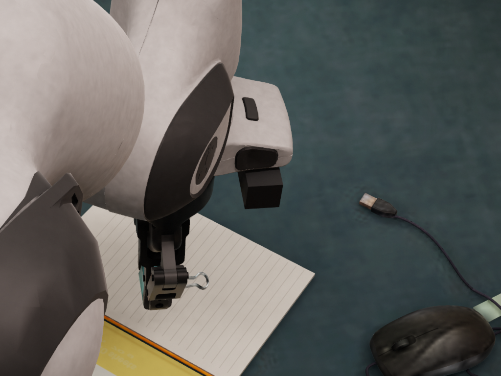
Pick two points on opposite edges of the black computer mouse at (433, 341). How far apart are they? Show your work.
Physical span ≈ 10.7 cm
Endpoints: (373, 358), (490, 326)
Span in pixels = √((490 - 373)² + (358 - 326)²) = 121 px
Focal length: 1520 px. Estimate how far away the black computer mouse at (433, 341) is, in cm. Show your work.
Depth = focal length · physical span / span in pixels = 1520 · 10.7 / 121 = 134.4 cm
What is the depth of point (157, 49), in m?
0.919
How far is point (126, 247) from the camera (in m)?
1.337
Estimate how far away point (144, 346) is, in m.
1.275
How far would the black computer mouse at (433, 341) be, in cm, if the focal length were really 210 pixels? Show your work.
Depth = focal length · physical span / span in pixels = 210 · 10.7 / 121 = 18.6 cm
